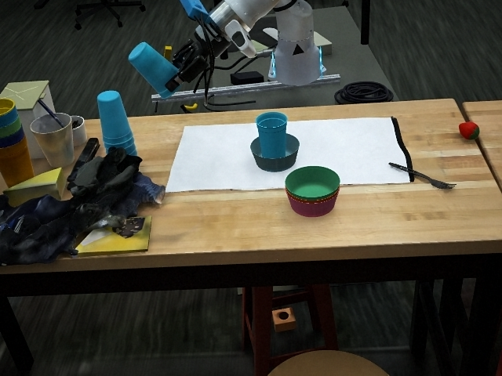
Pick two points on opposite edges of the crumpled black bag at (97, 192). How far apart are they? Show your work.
True span ≈ 15.2 cm
Opposite edges: (72, 194), (137, 189)
Span in pixels = sqrt((137 - 72)^2 + (194 - 189)^2) = 65 px
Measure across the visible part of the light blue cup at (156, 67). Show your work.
True span ≈ 12.6 cm
Opposite edges: (137, 46), (176, 90)
Span in pixels = sqrt((176 - 137)^2 + (90 - 46)^2) = 59 px
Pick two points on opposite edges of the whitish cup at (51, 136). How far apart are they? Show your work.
True span ≈ 14.9 cm
Opposite edges: (50, 108), (53, 167)
Span in pixels = sqrt((53 - 50)^2 + (167 - 108)^2) = 59 px
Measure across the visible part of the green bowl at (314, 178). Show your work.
True span ≈ 12.0 cm
Opposite edges: (284, 183), (339, 183)
Span in pixels = 339 - 284 = 55 px
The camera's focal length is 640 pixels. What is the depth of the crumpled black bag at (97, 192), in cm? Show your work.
Distance = focal length * true span / span in pixels = 640 * 15.2 / 65 = 149.7 cm
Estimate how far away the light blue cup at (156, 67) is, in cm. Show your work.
Distance = focal length * true span / span in pixels = 640 * 12.6 / 59 = 136.7 cm
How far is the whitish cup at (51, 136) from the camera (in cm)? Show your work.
Distance = focal length * true span / span in pixels = 640 * 14.9 / 59 = 161.6 cm
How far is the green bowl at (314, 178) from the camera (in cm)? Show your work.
Distance = focal length * true span / span in pixels = 640 * 12.0 / 55 = 139.6 cm
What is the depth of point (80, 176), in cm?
142.1
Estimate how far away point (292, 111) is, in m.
1.779
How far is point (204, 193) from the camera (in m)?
1.495
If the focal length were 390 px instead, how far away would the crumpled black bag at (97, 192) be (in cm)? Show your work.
Distance = focal length * true span / span in pixels = 390 * 15.2 / 65 = 91.2 cm
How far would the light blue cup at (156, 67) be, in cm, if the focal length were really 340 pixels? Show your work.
Distance = focal length * true span / span in pixels = 340 * 12.6 / 59 = 72.6 cm
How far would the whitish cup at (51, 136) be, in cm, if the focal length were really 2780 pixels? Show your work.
Distance = focal length * true span / span in pixels = 2780 * 14.9 / 59 = 702.1 cm
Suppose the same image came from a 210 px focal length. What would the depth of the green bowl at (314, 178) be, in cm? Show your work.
Distance = focal length * true span / span in pixels = 210 * 12.0 / 55 = 45.8 cm
